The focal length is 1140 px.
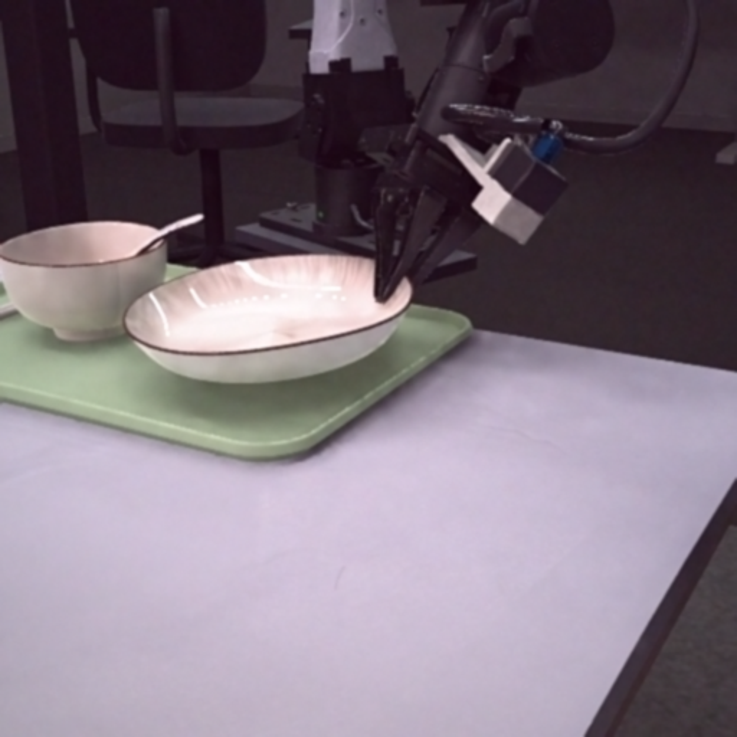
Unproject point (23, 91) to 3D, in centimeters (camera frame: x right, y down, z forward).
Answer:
(-59.0, -47.4, 195.9)

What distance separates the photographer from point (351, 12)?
3.004ft

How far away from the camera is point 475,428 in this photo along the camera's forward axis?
664 millimetres

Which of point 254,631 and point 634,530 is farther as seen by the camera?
point 634,530

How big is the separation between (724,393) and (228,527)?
329 millimetres

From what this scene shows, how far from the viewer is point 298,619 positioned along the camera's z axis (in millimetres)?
485

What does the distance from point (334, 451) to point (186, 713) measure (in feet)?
0.757

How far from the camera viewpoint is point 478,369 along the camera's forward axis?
29.55 inches

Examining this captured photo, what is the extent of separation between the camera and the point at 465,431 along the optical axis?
26.00 inches

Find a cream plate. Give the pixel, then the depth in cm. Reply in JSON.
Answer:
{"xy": [303, 330], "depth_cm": 72.5}

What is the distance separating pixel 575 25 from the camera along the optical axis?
673mm

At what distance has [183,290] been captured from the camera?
774mm

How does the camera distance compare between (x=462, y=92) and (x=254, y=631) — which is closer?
(x=254, y=631)

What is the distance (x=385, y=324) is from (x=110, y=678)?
0.283 metres

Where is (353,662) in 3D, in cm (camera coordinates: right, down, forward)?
(-0.6, 11.7, 45.6)

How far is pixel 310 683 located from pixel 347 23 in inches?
24.33

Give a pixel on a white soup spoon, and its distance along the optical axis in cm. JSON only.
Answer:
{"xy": [150, 245], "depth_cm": 80.2}

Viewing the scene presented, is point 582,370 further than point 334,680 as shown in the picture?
Yes

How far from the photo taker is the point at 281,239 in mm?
1024
